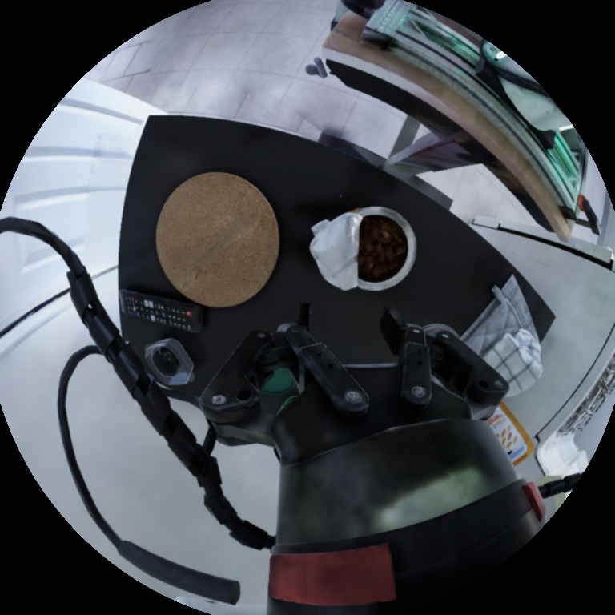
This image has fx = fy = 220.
more remote of the black remote control at (x=160, y=311) and the tin at (x=343, y=247) - the black remote control
point-to-point distance the black remote control at (x=160, y=311)–the tin at (x=343, y=247) - 28.4 centimeters
depth at point (x=303, y=429) - 6.6 centimeters
lens-to-round cork board at (x=237, y=251) distance - 26.2 centimeters
distance from the round cork board at (x=237, y=251) to point (x=468, y=311) - 35.8 centimeters
camera-nearest of point (x=427, y=385) and point (x=363, y=320) - point (x=427, y=385)
